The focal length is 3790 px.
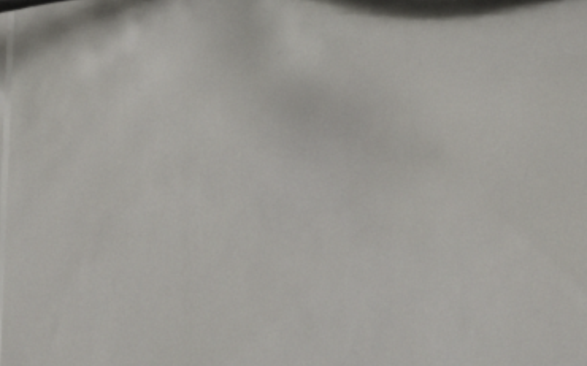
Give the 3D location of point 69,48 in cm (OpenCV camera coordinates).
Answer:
(-5.9, -3.6, 100.4)

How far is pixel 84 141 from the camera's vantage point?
3.256 ft

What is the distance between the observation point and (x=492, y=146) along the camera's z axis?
88.2cm

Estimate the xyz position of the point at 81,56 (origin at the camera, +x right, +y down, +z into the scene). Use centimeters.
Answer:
(-5.6, -3.3, 100.0)

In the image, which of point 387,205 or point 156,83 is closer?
point 387,205

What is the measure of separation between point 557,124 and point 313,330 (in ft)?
0.291

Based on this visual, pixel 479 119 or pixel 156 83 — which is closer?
pixel 479 119

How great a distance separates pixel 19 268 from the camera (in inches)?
39.51

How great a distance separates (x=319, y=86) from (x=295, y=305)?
0.178ft

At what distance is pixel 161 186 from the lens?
0.967m

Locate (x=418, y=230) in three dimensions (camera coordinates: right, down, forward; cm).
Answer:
(2.9, 1.1, 89.5)

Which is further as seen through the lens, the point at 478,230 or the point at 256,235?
the point at 256,235

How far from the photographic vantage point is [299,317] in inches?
36.24

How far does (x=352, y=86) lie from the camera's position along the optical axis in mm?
920

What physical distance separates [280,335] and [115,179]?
8.0cm

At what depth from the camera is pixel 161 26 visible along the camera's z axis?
0.978 m

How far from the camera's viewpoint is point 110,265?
97.6 centimetres

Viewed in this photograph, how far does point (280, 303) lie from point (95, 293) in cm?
7.1

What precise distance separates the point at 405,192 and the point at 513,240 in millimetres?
39

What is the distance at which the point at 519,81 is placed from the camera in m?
0.879

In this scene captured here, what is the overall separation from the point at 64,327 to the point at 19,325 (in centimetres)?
1.9
